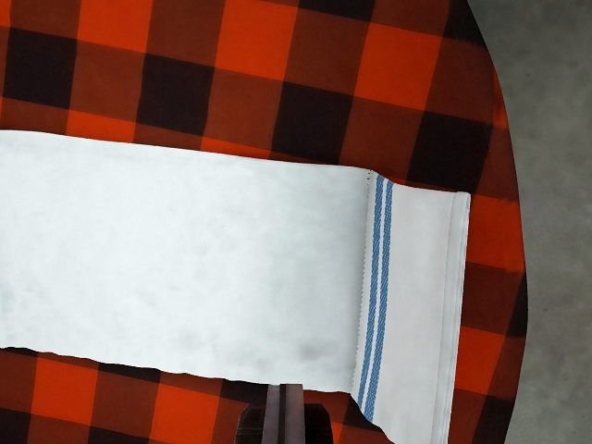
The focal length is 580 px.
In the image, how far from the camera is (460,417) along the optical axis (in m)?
0.361

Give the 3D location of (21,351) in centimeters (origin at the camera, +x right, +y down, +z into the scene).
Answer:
(-17.8, 8.4, 37.3)

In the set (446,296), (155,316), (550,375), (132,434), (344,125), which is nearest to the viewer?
(446,296)

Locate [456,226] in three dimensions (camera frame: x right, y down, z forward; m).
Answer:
(0.069, 0.002, 0.247)

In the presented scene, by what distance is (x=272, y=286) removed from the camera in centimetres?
34.9

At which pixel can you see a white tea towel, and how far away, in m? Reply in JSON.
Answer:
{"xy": [90, 251], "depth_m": 0.352}

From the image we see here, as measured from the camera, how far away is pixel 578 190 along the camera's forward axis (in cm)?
105.5

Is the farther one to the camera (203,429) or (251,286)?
(203,429)

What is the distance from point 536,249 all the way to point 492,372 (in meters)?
0.801

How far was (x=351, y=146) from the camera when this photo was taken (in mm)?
332

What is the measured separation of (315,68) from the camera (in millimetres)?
325

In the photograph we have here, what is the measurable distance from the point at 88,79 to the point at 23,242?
0.354 ft

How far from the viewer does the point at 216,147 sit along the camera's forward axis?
33.8 centimetres

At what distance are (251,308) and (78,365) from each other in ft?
0.401

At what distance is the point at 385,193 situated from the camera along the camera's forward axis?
31.5 cm

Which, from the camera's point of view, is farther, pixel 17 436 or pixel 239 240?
pixel 17 436

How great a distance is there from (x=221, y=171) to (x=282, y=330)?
0.104 m

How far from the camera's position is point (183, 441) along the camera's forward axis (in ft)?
1.242
